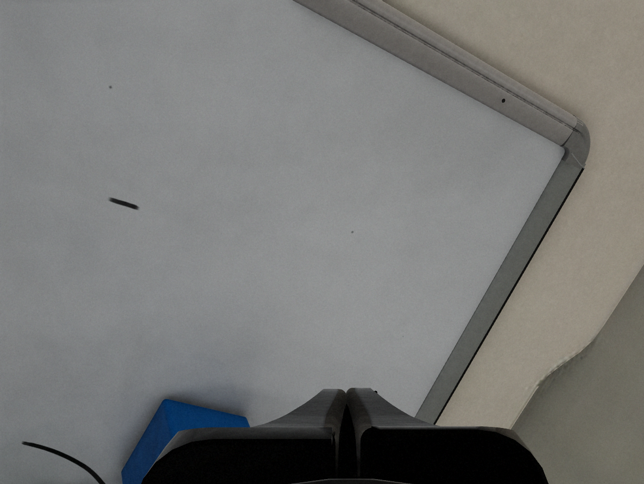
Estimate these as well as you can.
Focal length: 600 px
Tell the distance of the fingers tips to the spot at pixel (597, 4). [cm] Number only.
27.1
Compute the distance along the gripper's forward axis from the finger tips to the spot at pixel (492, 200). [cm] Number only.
18.4
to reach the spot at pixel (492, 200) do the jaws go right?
Yes
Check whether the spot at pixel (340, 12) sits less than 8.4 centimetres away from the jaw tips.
No
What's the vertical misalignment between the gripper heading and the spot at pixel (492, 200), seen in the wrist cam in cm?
5.2 up
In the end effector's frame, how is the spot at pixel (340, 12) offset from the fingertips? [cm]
0.3 left / 12.9 up / 11.3 forward
